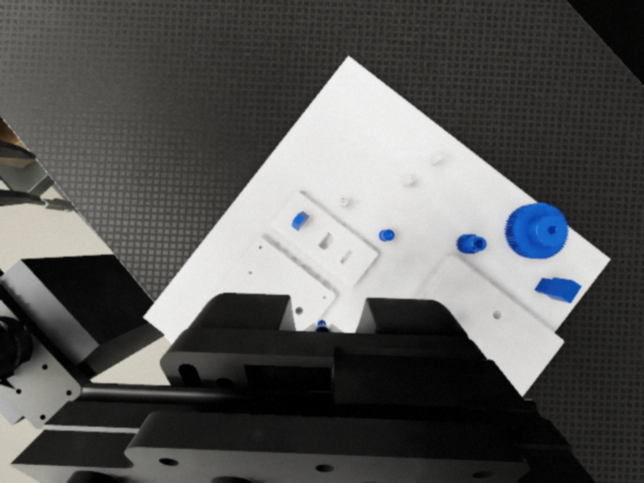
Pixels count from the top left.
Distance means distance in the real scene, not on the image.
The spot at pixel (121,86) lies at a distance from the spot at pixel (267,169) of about 0.204m.
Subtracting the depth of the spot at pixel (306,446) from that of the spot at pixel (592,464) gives 0.203m.
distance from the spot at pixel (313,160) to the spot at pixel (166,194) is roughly 0.179m
